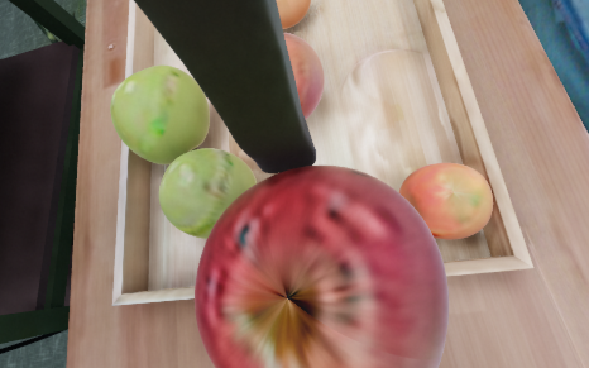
foreground pick, the green apple @ <159, 108> vs the red apple @ <283, 323>: The red apple
camera depth of point <66, 219>: 42.6cm
depth reading for point <199, 347>: 24.8cm
d(point <66, 219>, the red apple @ <283, 323>): 48.6cm
nearer item, point <51, 159> vs point <550, 113>: Point <550, 113>
Euclidean point <199, 347>–the green apple @ <159, 108>: 19.4cm
point <25, 23> / point <571, 165> distance: 175.7cm
